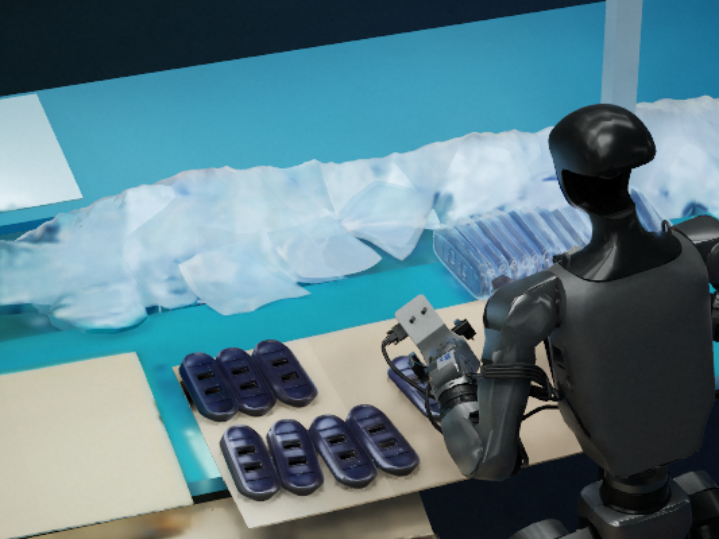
- depth of the spot at pixel column 391, row 485: 3.24 m
- depth of the crumpled bag at column 209, row 187: 3.71 m
- depth of the plastic bag at column 236, row 283: 3.64 m
- depth of the spot at pixel column 596, row 298: 3.02 m
- depth of the spot at pixel column 269, row 178: 3.76 m
